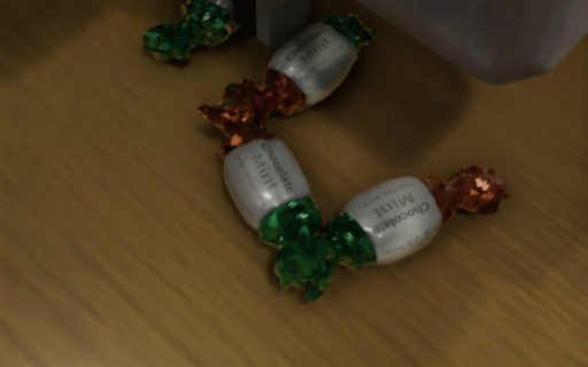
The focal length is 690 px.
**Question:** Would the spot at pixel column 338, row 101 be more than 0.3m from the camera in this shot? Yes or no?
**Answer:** No.

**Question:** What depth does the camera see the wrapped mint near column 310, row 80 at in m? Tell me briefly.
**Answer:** Roughly 0.19m from the viewpoint.

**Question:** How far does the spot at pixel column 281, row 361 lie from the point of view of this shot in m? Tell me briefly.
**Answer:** Approximately 0.16m.

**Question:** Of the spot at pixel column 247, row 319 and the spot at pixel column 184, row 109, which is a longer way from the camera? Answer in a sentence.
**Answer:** The spot at pixel column 184, row 109 is farther.

